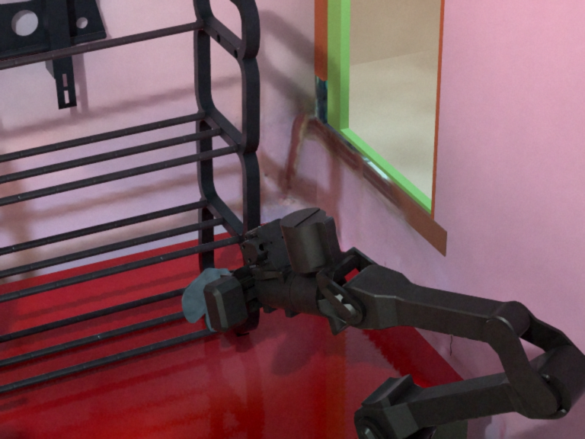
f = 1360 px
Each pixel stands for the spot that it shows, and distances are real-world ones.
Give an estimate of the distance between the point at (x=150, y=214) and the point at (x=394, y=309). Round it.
about 2 feet

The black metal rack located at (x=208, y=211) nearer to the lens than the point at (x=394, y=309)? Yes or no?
no

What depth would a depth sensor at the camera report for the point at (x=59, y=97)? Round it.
about 7 feet

